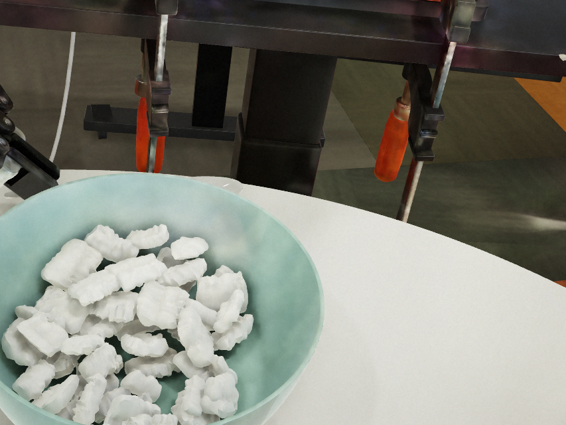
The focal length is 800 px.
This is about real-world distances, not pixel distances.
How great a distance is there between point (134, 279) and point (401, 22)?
31.1cm

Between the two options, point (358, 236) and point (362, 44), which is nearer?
point (358, 236)

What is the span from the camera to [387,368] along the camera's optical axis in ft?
1.488

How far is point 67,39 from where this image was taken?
85.69 inches

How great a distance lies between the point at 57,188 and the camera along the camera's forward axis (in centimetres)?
42.2

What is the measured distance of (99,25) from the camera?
1.846 ft

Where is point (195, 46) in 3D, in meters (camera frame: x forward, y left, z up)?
(2.261, 0.246, 0.467)

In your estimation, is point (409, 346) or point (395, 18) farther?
point (395, 18)

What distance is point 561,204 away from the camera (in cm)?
194.2

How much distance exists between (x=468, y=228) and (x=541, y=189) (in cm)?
28.9

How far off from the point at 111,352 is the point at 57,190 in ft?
0.297

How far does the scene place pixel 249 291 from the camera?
45.0 cm

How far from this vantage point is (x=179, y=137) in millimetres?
1845

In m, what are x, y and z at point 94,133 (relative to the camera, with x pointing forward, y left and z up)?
(1.861, 0.436, 0.182)

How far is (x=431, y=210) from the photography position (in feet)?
6.035

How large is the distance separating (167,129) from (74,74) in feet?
5.103
